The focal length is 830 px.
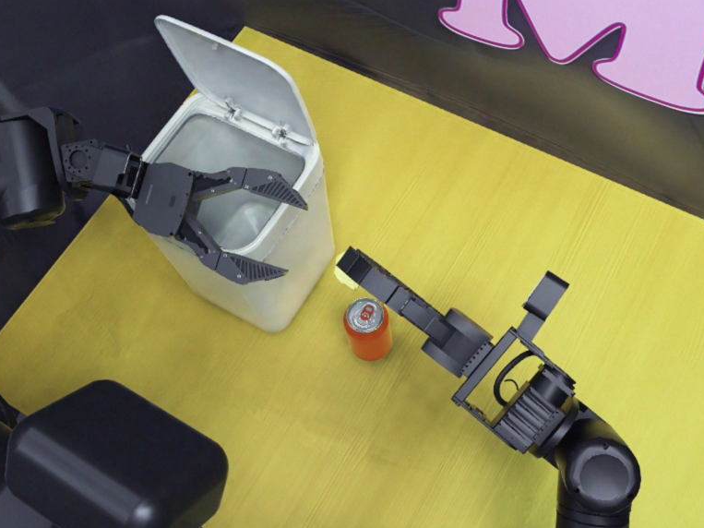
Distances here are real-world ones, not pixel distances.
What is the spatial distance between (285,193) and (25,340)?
2.152 ft

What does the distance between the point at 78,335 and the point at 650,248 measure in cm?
92.5

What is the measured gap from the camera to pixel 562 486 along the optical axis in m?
0.858

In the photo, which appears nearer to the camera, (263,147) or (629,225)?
(263,147)

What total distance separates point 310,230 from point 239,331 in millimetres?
230

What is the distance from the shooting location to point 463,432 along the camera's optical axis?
121.5cm

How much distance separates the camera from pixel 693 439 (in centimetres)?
117.8

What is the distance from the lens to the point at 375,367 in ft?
4.172

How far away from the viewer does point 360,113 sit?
4.866 ft

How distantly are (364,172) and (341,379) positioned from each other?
37.3 cm

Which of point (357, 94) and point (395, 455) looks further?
point (357, 94)

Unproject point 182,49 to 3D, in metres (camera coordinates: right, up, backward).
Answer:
(-0.217, 0.274, -1.066)

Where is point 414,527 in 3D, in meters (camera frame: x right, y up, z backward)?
(0.088, -0.370, -1.163)

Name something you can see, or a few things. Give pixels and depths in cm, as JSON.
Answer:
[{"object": "orange pop can", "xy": [364, 313], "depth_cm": 119.2}]

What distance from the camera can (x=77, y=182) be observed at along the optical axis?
95.2 cm

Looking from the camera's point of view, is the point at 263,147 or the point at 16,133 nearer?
the point at 16,133

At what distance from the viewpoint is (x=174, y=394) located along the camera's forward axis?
4.213 feet

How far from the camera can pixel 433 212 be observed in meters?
1.380
